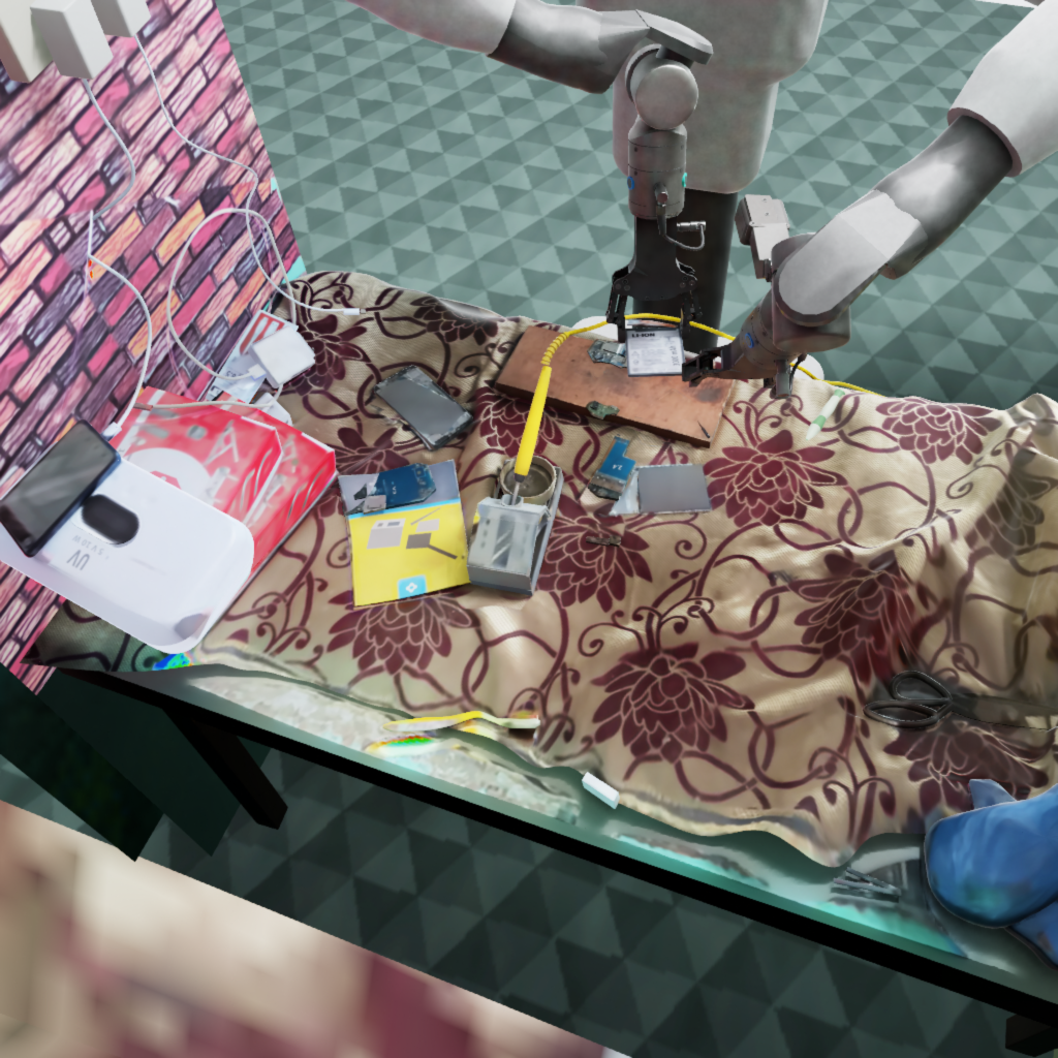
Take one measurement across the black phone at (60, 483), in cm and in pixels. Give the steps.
True span ≈ 13.2 cm
Opposite edges: (10, 535), (104, 438)
Apparent span = √((104 − 10)² + (535 − 438)²) = 135 px
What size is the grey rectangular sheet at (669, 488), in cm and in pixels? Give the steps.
True span ≈ 9.7 cm
Opposite edges: (623, 491), (705, 487)
Apparent span = √((705 − 623)² + (491 − 487)²) = 82 px
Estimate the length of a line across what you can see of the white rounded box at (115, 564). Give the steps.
True span ≈ 14.5 cm
Opposite edges: (89, 611), (163, 480)
Apparent span = √((163 − 89)² + (611 − 480)²) = 150 px
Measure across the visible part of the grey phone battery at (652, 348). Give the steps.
True span ≈ 6.4 cm
Opposite edges: (625, 348), (683, 348)
Apparent span = 683 − 625 = 58 px
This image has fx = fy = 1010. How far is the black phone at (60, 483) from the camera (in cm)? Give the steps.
Depth = focal length × true span / apparent span = 1010 × 13.2 / 135 = 98.8 cm
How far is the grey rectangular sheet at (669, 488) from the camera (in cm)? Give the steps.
Depth = focal length × true span / apparent span = 1010 × 9.7 / 82 = 119.5 cm
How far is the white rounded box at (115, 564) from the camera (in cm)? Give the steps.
Depth = focal length × true span / apparent span = 1010 × 14.5 / 150 = 97.6 cm
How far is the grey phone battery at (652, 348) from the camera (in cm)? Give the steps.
Depth = focal length × true span / apparent span = 1010 × 6.4 / 58 = 111.4 cm
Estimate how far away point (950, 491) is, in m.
1.166
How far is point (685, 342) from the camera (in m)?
1.443
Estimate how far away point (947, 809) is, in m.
0.946
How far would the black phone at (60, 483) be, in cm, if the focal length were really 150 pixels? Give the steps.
Depth = focal length × true span / apparent span = 150 × 13.2 / 135 = 14.7 cm
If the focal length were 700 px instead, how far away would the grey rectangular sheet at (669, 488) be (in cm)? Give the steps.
Depth = focal length × true span / apparent span = 700 × 9.7 / 82 = 82.8 cm
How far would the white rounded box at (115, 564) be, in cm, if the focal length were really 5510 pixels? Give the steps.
Depth = focal length × true span / apparent span = 5510 × 14.5 / 150 = 532.6 cm
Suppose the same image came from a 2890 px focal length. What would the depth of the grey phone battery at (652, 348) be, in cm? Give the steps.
Depth = focal length × true span / apparent span = 2890 × 6.4 / 58 = 318.9 cm
